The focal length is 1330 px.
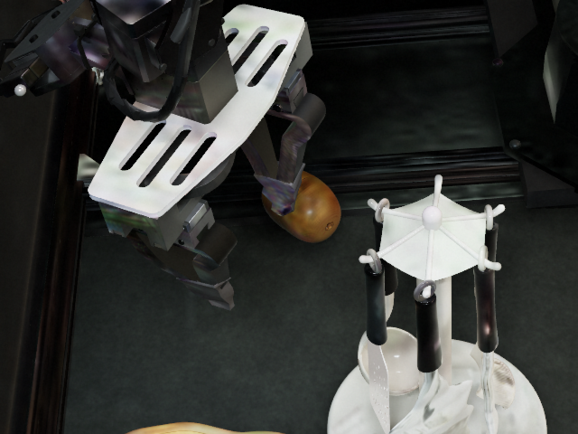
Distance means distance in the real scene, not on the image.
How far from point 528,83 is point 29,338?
0.42 meters

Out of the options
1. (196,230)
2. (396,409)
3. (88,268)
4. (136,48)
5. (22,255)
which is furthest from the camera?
(88,268)

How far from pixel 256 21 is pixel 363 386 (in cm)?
27.9

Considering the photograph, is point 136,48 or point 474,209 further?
point 474,209

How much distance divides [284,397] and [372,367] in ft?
0.36

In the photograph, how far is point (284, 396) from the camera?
884 millimetres

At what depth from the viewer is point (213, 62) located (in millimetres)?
638

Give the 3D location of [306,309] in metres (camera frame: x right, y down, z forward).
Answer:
(0.012, 0.065, 0.932)

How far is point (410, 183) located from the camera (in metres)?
1.00

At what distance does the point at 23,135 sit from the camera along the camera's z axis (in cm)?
93.9

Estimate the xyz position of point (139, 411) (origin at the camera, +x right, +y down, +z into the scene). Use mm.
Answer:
(-99, 129, 886)

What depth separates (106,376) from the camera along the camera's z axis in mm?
908

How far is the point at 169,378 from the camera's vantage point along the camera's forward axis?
0.90 metres

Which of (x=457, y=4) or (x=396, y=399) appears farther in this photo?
(x=457, y=4)

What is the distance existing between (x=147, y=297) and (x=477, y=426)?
258 millimetres

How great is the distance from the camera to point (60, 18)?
683 mm

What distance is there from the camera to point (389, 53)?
110.8cm
